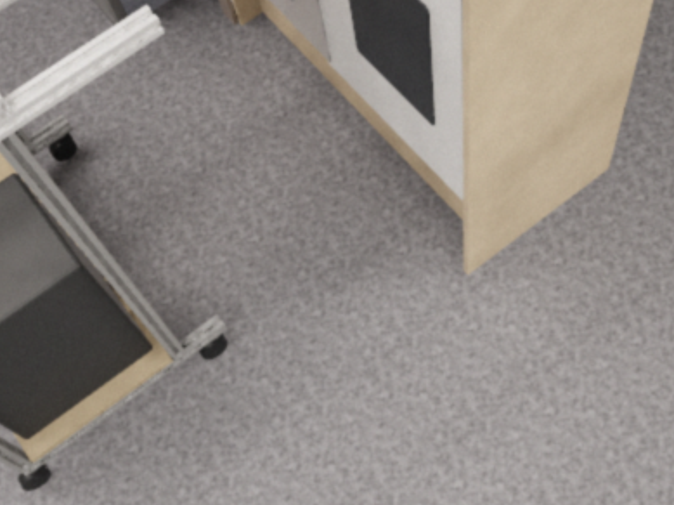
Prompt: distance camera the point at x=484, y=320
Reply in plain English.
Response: From the lens, the point at x=484, y=320 is about 4.3 feet away.

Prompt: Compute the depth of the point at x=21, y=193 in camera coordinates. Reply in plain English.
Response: Along the camera's viewing axis, the point at x=21, y=193 is 3.5 feet out.

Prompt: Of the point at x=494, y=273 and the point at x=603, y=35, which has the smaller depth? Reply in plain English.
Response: For the point at x=494, y=273 versus the point at x=603, y=35, closer to the camera is the point at x=603, y=35.

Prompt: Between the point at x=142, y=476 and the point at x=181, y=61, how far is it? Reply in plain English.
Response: The distance from the point at x=181, y=61 to the point at x=142, y=476 is 2.3 feet.

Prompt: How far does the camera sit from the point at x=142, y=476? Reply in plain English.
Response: The depth at the point at x=142, y=476 is 4.2 feet.

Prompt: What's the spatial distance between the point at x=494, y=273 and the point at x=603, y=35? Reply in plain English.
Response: The point at x=494, y=273 and the point at x=603, y=35 sit about 1.3 feet from each other.

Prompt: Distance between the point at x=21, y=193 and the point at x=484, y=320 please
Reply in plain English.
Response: Measured in 3D, the distance from the point at x=21, y=193 to the point at x=484, y=320 is 2.1 feet.

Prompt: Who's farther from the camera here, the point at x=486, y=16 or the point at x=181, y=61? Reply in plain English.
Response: Out of the point at x=486, y=16 and the point at x=181, y=61, the one further from the camera is the point at x=181, y=61.

